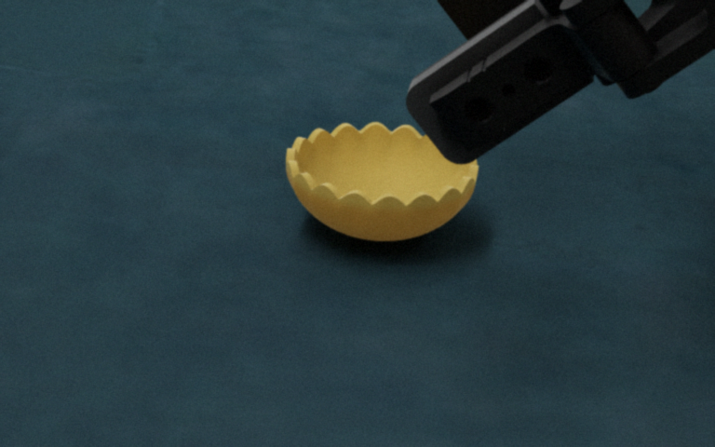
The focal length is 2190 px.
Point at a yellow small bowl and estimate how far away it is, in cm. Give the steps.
Location: (350, 194)
Opposite edges: (289, 181), (475, 181)
Size in pixels = 475 - 289 = 186 px
Physical size ~ 4.5 cm
Distance from the camera = focal length * physical size / size in pixels = 2190 * 4.5 / 186 = 53.0 cm
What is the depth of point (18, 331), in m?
0.489
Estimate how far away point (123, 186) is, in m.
0.565
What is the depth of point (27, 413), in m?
0.456
